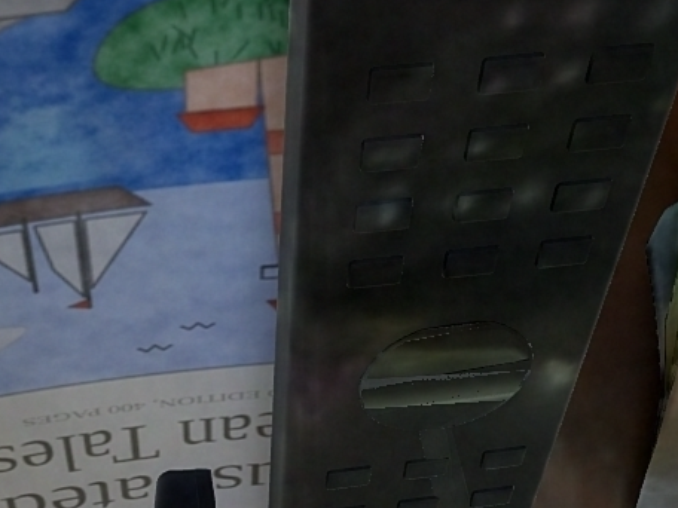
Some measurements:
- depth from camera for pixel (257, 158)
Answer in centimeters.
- about 19.4 cm
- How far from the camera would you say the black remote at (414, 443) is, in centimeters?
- about 22.0 cm
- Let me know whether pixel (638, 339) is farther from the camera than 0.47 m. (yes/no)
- no
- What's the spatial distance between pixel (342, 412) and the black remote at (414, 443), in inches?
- about 0.7 in
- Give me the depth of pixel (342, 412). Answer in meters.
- about 0.208 m
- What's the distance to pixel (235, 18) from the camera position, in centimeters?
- about 17.4 cm
